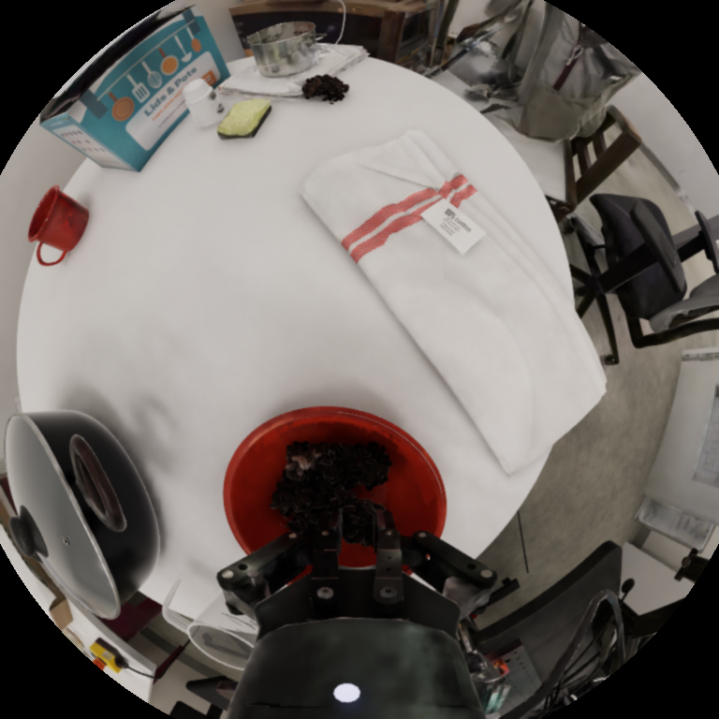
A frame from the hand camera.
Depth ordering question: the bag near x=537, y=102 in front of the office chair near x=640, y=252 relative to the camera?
Yes

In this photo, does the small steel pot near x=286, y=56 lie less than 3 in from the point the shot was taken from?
No

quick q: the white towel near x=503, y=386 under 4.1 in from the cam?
No

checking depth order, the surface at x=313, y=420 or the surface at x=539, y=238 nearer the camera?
The surface at x=313, y=420

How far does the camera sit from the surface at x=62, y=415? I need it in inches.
6.7 in

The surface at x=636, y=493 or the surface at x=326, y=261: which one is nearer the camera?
The surface at x=326, y=261

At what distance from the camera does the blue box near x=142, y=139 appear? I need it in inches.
8.2 in

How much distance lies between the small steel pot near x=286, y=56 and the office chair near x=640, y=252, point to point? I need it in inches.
31.6 in

